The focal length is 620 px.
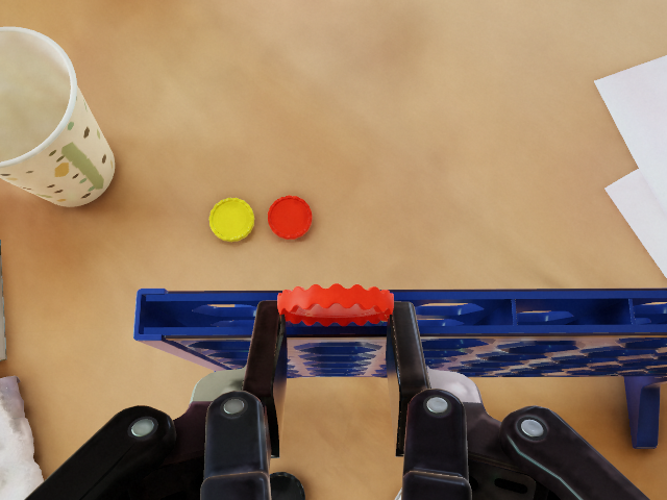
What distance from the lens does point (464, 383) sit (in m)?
0.14

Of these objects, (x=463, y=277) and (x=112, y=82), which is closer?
(x=463, y=277)

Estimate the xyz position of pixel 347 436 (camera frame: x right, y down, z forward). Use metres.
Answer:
(0.009, 0.123, 0.406)

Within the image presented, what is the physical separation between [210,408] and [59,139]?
277 mm

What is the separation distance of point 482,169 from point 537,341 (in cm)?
27.5

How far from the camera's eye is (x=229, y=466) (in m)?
0.12

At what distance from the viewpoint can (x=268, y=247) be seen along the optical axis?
0.44 meters

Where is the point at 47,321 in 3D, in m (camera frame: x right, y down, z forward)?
(-0.198, 0.049, 0.426)

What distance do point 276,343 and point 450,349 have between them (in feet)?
0.27

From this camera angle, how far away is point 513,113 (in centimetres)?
46.7

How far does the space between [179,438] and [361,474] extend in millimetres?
295

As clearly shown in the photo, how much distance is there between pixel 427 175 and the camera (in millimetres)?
454

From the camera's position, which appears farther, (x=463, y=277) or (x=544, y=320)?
(x=463, y=277)

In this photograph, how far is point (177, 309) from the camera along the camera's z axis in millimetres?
197

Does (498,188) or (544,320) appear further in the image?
(498,188)

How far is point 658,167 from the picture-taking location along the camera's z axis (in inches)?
17.80

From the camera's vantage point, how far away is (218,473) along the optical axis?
11.3cm
